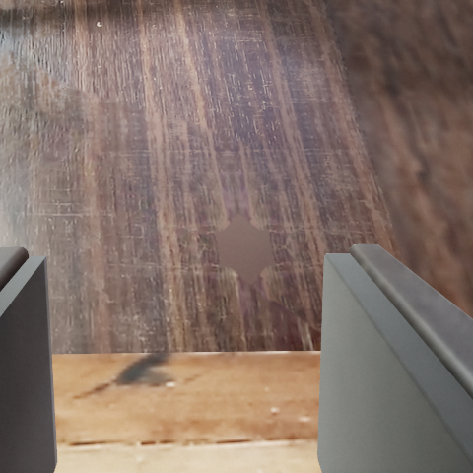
Relative to the hand, does the surface at column 245, row 273 fall on the left or right?
right

Q: how far are the fingertips from the surface at column 239, row 343?
16 centimetres

